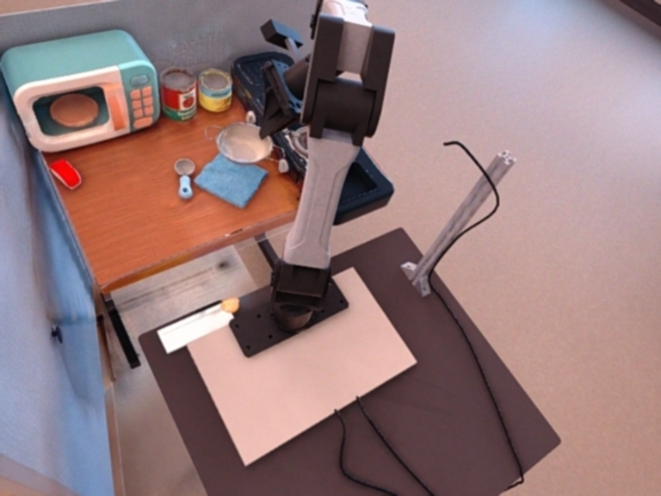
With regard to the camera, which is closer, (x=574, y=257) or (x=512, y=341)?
(x=512, y=341)

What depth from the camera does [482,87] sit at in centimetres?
249.1

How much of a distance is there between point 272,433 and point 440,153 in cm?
169.9

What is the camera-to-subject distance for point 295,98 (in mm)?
847

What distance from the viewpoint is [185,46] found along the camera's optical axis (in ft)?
3.289

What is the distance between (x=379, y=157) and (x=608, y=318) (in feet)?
3.585

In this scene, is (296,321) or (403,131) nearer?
(296,321)

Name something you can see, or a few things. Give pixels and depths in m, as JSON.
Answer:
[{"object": "tomato sauce can", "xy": [177, 103], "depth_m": 0.962}, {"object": "silver metal wok", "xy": [241, 135], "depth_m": 0.911}, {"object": "blue rag", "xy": [241, 177], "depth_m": 0.950}]

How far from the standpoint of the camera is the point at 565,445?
1.580 meters

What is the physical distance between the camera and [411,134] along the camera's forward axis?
2.195 m

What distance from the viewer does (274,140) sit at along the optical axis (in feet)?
3.217

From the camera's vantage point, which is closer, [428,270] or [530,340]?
[428,270]

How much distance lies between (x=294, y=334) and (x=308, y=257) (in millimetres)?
171

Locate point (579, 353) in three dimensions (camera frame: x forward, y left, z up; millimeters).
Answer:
(1776, -896, -379)

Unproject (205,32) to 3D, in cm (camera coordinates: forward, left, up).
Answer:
(100.1, 25.4, 43.7)

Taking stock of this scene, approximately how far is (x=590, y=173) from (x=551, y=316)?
2.854 feet

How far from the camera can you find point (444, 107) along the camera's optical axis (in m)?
2.345

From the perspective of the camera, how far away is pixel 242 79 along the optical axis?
3.414 ft
